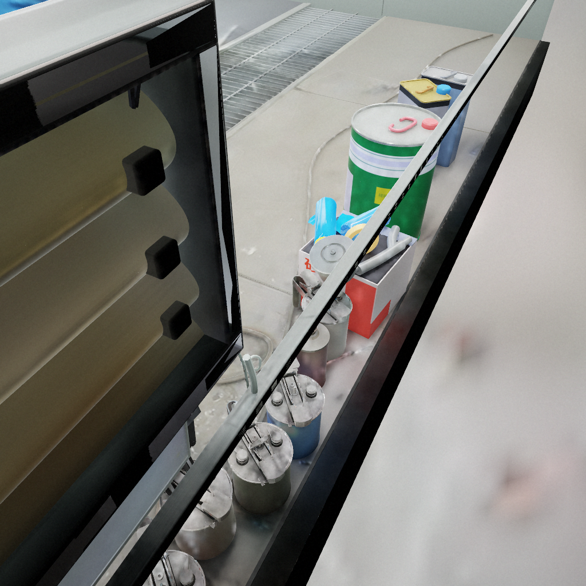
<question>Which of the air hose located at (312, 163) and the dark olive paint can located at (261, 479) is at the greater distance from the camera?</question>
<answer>The air hose</answer>
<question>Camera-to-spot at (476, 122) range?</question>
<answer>84.0 inches</answer>
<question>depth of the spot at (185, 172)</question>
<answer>13.4 inches</answer>
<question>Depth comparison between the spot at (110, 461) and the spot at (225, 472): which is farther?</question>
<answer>The spot at (225, 472)</answer>
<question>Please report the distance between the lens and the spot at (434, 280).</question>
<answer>56.6 inches</answer>
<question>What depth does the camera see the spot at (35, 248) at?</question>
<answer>10.1 inches</answer>
